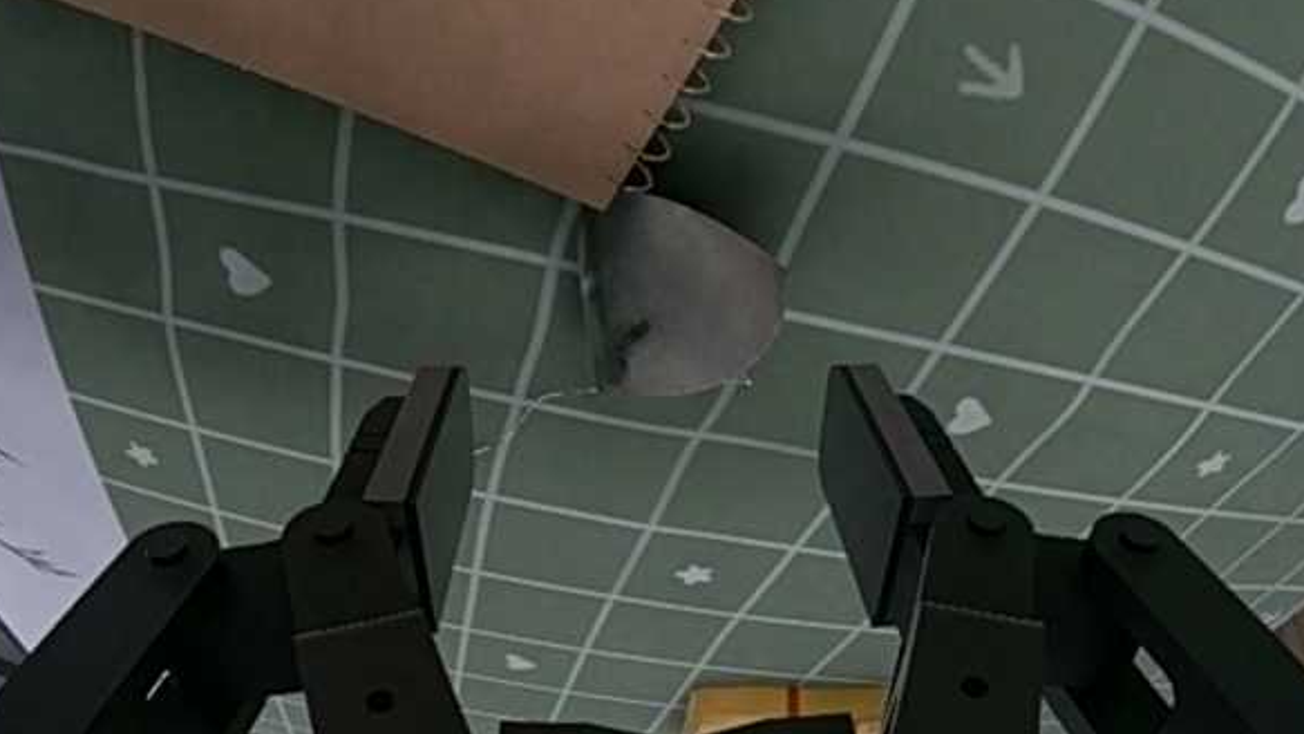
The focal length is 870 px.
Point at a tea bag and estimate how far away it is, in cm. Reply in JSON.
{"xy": [687, 314], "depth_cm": 16.0}
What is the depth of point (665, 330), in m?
0.164
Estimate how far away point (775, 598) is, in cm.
28.3
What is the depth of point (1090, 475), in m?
0.232
